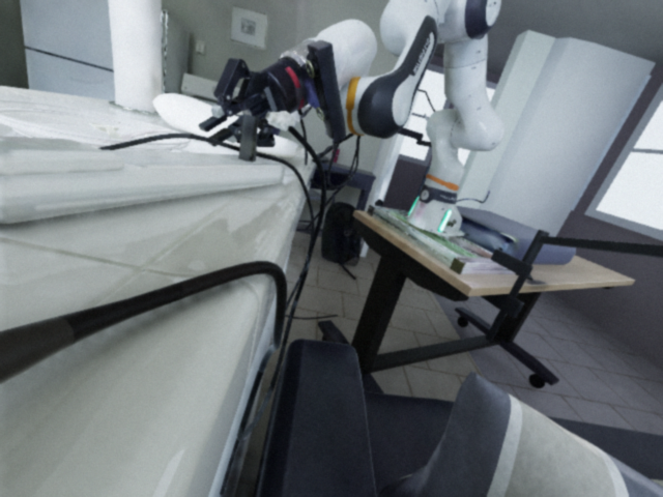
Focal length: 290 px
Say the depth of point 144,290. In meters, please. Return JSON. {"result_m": 0.116}
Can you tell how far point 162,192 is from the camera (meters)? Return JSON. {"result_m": 0.202}
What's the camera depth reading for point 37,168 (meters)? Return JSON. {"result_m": 0.134}
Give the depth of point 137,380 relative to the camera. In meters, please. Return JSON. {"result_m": 0.076}
